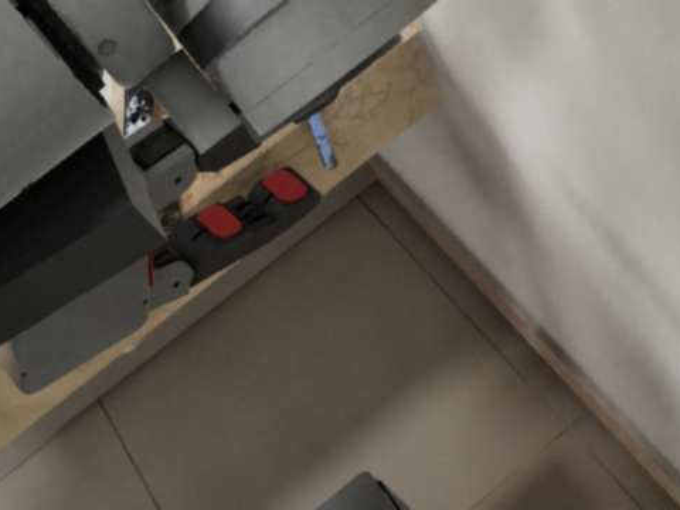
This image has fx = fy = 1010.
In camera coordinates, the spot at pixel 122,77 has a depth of 34 centimeters.
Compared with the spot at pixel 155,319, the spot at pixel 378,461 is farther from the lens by 60 centimeters.
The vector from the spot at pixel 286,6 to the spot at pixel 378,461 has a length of 131 centimeters.
